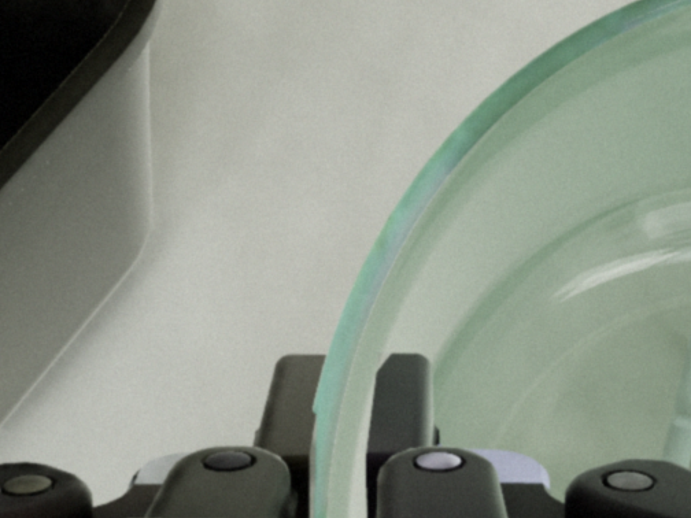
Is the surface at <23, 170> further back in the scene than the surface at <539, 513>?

Yep

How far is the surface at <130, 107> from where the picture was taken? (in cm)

32.1 centimeters

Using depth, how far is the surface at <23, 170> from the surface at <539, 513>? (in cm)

14.2 centimeters

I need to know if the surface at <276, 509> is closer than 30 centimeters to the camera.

Yep

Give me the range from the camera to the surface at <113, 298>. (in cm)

43.0 centimeters

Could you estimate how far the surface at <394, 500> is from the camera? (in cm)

14.6 centimeters

